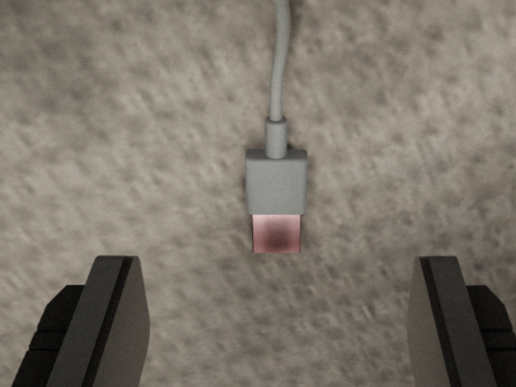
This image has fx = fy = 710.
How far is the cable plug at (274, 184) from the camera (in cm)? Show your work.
Real size: about 1.4 cm
Edges: (245, 184), (307, 184)
Size in pixels = 307 - 245 = 62 px
Distance = focal length * real size / size in pixels = 710 * 1.4 / 62 = 16.0 cm
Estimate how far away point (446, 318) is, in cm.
11.1
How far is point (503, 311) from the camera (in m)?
0.118
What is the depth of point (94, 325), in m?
0.110
